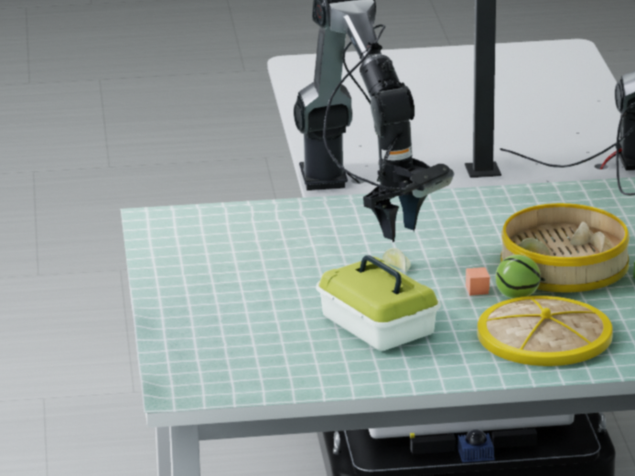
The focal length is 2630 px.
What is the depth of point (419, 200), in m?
4.49
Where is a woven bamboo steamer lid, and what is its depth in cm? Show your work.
Position in the image: (576, 324)
Opposite edges: (477, 330), (612, 330)
Size in pixels = 612 - 477 = 135 px
Physical size ≈ 21.9 cm
Distance = focal length * physical size / size in pixels = 2630 * 21.9 / 135 = 426.6 cm
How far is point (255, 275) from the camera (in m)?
4.50
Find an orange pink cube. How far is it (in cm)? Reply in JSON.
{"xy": [482, 282], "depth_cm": 441.4}
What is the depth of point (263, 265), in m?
4.54
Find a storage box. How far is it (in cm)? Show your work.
Position in the image: (399, 318)
Opposite edges: (324, 272), (430, 334)
Size in pixels = sqrt((430 - 324)^2 + (334 - 272)^2) = 123 px
Physical size ≈ 20.2 cm
Distance = focal length * physical size / size in pixels = 2630 * 20.2 / 123 = 431.9 cm
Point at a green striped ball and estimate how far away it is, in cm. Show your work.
Position in the image: (521, 279)
Opposite edges: (501, 293), (533, 260)
Size in pixels = sqrt((533 - 501)^2 + (293 - 260)^2) = 46 px
Physical size ≈ 7.6 cm
Distance = focal length * physical size / size in pixels = 2630 * 7.6 / 46 = 434.5 cm
